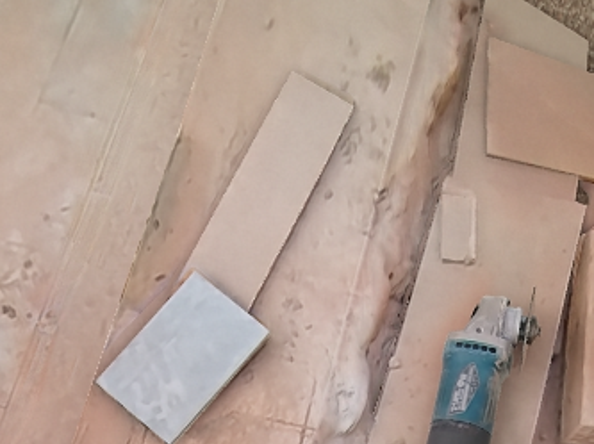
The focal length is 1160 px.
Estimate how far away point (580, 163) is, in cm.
129.9
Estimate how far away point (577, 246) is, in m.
1.281
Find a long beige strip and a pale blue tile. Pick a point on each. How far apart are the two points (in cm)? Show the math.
Long beige strip: at (220, 259), depth ≈ 120.9 cm
Pale blue tile: at (181, 375), depth ≈ 115.3 cm
Difference in the image plane ≈ 12.5 cm
Depth difference = 120.9 - 115.3 = 5.6 cm
Straight-line distance = √(difference in the image plane² + depth difference²) = √(12.5² + 5.6²) = 13.7 cm
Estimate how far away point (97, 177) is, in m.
1.443
